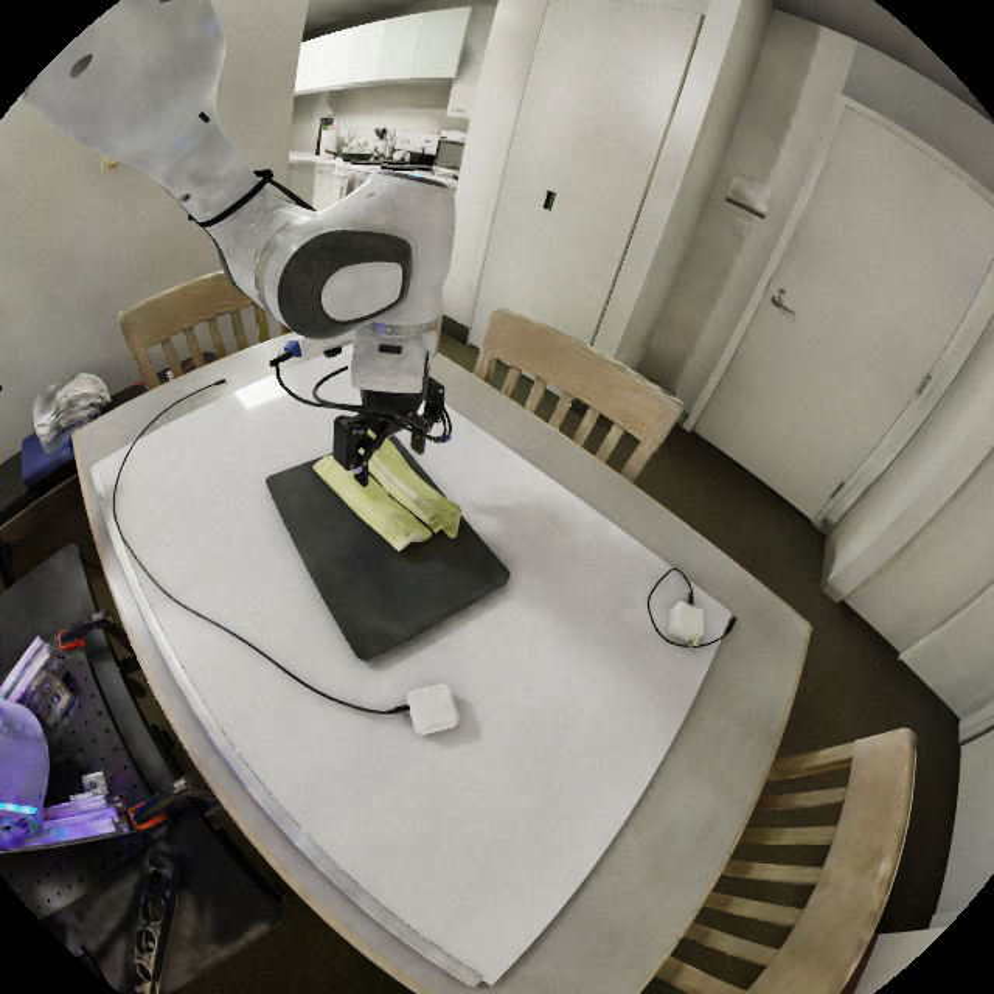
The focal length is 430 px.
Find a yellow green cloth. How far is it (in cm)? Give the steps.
Location: (392, 468)
Opposite edges: (365, 521), (413, 470)
Span in the image = sqrt((413 - 365)**2 + (521 - 470)**2) = 70 px
True span ~ 9.3 cm
Depth = focal length * true span / span in the image = 430 * 9.3 / 70 = 57.1 cm
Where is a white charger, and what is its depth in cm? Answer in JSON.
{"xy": [435, 715], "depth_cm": 38.5}
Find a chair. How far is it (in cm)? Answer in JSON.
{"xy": [872, 794], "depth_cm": 30.8}
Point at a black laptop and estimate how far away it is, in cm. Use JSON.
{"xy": [404, 590], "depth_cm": 48.7}
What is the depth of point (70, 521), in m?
1.127
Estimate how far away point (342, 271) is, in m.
0.254
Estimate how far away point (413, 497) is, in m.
0.528
